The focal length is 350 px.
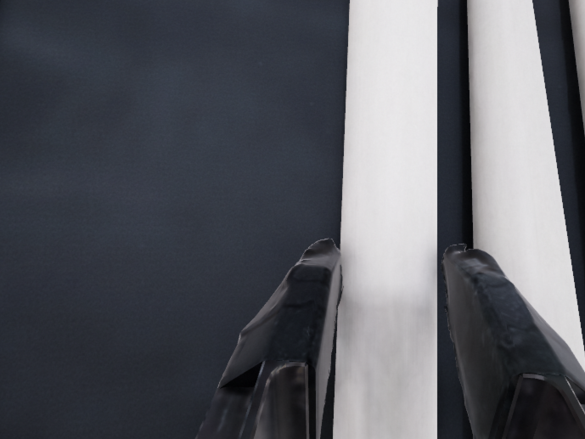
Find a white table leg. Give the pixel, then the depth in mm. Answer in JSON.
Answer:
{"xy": [406, 288], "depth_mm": 94}

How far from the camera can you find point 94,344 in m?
0.151

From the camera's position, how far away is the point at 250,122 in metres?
0.167

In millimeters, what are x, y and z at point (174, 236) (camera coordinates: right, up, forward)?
(-46, -6, 158)

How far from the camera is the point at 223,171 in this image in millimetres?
163

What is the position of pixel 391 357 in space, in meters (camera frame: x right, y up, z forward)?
(0.027, -0.036, 0.092)

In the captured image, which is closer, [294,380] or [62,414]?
[294,380]

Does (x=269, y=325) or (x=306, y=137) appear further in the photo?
(x=306, y=137)

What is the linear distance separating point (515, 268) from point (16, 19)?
0.783 feet

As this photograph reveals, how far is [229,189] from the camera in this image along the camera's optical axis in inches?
6.37

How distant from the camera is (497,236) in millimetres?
126

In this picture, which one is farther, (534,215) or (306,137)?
(306,137)

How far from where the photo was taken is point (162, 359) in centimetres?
15.0

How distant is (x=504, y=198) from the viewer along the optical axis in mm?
127

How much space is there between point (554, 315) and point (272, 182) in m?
0.124

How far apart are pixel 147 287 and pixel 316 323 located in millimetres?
109

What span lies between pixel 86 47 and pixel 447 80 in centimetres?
17.7

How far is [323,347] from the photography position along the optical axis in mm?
64
